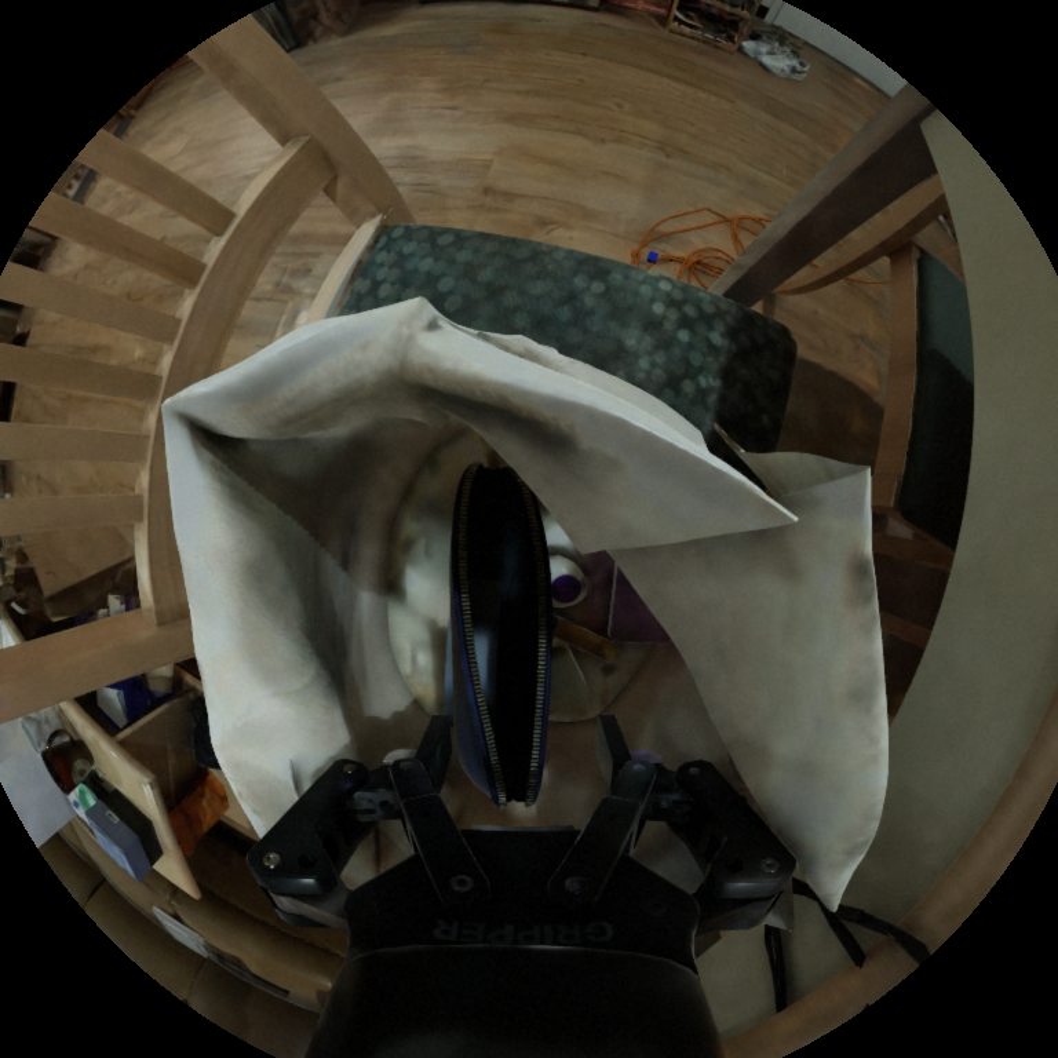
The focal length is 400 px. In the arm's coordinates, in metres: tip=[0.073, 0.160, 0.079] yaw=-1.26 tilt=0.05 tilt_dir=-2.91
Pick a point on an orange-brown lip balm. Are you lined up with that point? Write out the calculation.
Orange-brown lip balm: pixel (604, 649)
Where the gripper would land: (526, 643)
Offset right in the picture ≈ 0.058 m
Offset up in the picture ≈ -0.015 m
Picture right, in the arm's axes = (cos(yaw), sin(yaw)) = (cos(-1.26), sin(-1.26)) = (0.306, -0.952)
Picture up, in the arm's axes = (-sin(yaw), cos(yaw)) = (0.952, 0.306)
Move = offset right × picture right + offset up × picture up = 0.058 × (0.306, -0.952) + (-0.015) × (0.952, 0.306) = (0.003, -0.060) m
New position = tip + move = (0.073, 0.160) + (0.003, -0.060) = (0.076, 0.100) m
Length of the move = √(0.003² + (-0.060)²) = 0.060 m
Lined up (within 0.02 m)? 0.060 ≥ 0.02, so no
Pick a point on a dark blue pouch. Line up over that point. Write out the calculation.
Dark blue pouch: pixel (484, 529)
Where the gripper would land: (526, 643)
Offset right in the picture ≈ -0.031 m
Offset up in the picture ≈ 0.075 m
Picture right, in the arm's axes = (cos(yaw), sin(yaw)) = (cos(-1.26), sin(-1.26)) = (0.306, -0.952)
Picture up, in the arm's axes = (-sin(yaw), cos(yaw)) = (0.952, 0.306)
Move = offset right × picture right + offset up × picture up = -0.031 × (0.306, -0.952) + 0.075 × (0.952, 0.306) = (0.062, 0.052) m
New position = tip + move = (0.073, 0.160) + (0.062, 0.052) = (0.135, 0.212) m
Length of the move = √(0.062² + 0.052²) = 0.081 m
Lined up before moving (within 0.02 m)? 0.081 ≥ 0.02, so no
